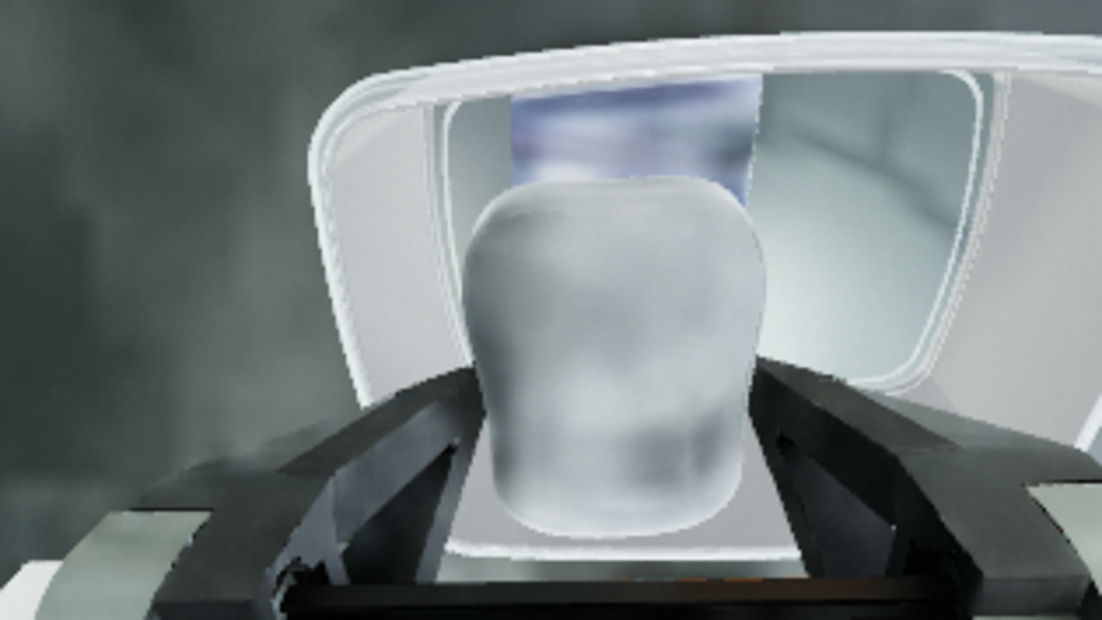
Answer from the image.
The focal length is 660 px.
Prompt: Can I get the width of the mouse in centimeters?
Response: 5.6 centimetres

